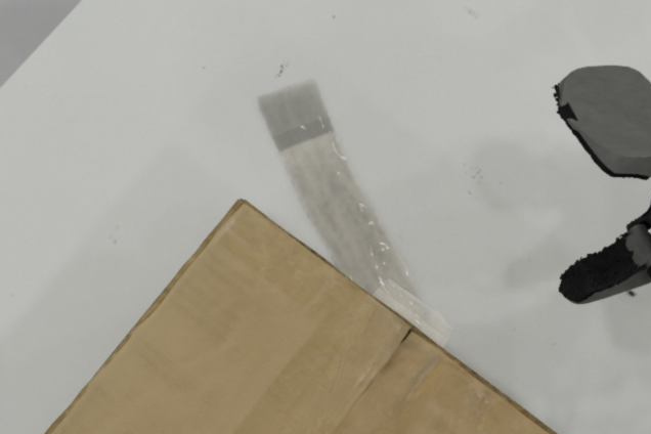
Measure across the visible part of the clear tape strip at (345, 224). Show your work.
True size: about 4.4 cm
Edges: (322, 237), (373, 209)
Size in the image = sqrt((373 - 322)^2 + (237 - 209)^2) = 58 px
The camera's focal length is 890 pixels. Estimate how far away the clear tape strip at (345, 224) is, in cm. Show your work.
Depth = focal length * true size / size in the image = 890 * 4.4 / 58 = 67.5 cm
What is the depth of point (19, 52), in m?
1.38
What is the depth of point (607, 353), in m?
0.67
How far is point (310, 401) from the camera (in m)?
0.47
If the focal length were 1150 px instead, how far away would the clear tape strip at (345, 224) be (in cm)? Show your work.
Depth = focal length * true size / size in the image = 1150 * 4.4 / 58 = 87.2 cm
